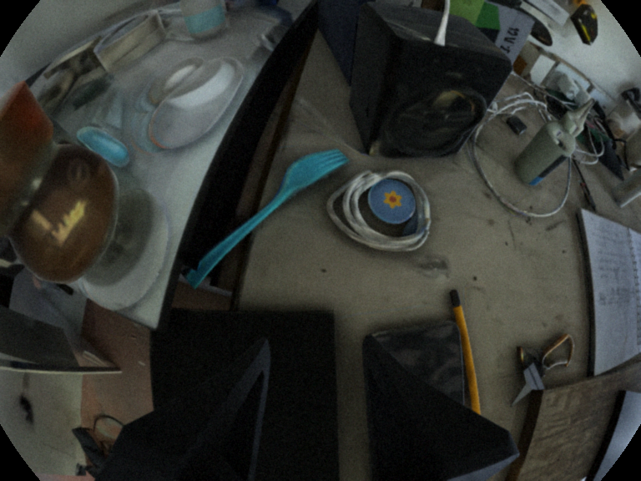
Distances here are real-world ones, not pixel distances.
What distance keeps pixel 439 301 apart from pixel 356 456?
0.15 metres

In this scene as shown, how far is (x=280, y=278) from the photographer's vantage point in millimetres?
199

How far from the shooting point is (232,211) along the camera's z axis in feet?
0.78

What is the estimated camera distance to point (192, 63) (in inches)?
7.09

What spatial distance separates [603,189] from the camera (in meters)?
0.24

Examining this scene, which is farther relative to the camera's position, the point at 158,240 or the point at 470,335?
the point at 470,335

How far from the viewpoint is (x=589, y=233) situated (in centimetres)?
20.2

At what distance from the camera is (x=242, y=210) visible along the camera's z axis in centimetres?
23.8

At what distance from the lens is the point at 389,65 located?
0.14 m

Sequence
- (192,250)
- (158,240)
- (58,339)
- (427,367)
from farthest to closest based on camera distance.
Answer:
(58,339) → (192,250) → (427,367) → (158,240)

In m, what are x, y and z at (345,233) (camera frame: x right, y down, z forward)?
(0.020, -0.006, 0.204)

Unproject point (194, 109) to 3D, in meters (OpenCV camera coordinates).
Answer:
(-0.095, -0.098, 0.158)

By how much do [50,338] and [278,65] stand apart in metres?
1.36

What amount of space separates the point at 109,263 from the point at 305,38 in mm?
404

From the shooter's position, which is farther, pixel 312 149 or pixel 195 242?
pixel 312 149

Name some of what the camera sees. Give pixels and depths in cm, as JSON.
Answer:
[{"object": "black speaker", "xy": [428, 102], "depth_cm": 16.9}, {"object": "yellow pencil", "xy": [471, 381], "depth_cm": 16.3}, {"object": "blue plastic fork", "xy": [310, 175], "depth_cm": 21.2}]

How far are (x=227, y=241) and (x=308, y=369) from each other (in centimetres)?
12.0

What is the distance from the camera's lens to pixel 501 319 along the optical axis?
0.608ft
